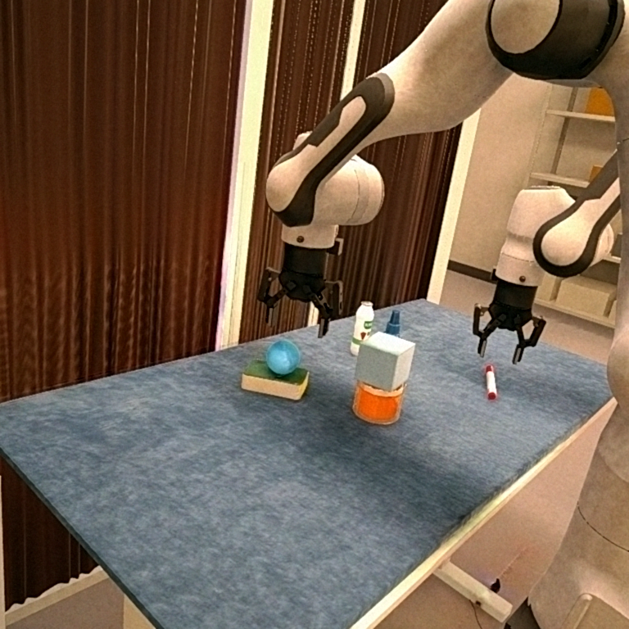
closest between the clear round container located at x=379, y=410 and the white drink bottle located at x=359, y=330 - The clear round container.
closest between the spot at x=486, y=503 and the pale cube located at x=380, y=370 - The spot at x=486, y=503.
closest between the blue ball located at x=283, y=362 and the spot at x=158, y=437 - The spot at x=158, y=437.
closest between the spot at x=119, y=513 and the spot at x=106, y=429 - The spot at x=119, y=513.
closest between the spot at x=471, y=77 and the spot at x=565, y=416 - The spot at x=471, y=77.
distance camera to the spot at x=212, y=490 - 780 millimetres.
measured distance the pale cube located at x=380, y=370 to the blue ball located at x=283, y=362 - 176 millimetres.
